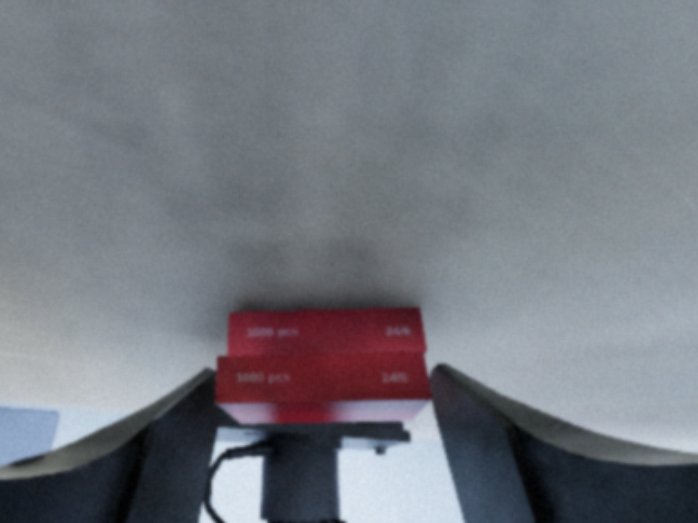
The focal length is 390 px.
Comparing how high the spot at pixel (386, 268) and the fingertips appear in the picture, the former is higher.
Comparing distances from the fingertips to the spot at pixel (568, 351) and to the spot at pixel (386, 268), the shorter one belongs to the spot at pixel (386, 268).
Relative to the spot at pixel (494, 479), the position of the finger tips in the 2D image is higher.
